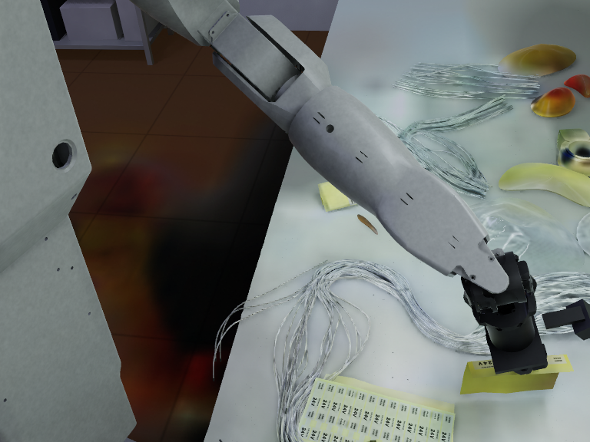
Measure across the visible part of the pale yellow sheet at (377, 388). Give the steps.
Real size ~ 18.9 cm
Edge pixels: (335, 378), (453, 408)
Apparent size = sqrt((453 - 335)**2 + (408 - 378)**2) = 122 px
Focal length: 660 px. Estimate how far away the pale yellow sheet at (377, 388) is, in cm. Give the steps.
Depth = focal length * real size / apparent size = 660 * 18.9 / 122 = 102.2 cm
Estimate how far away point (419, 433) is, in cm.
98.1
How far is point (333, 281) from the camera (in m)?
1.238
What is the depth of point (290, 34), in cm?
87.5
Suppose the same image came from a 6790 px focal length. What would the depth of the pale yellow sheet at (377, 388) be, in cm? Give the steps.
Depth = focal length * real size / apparent size = 6790 * 18.9 / 122 = 1051.9 cm
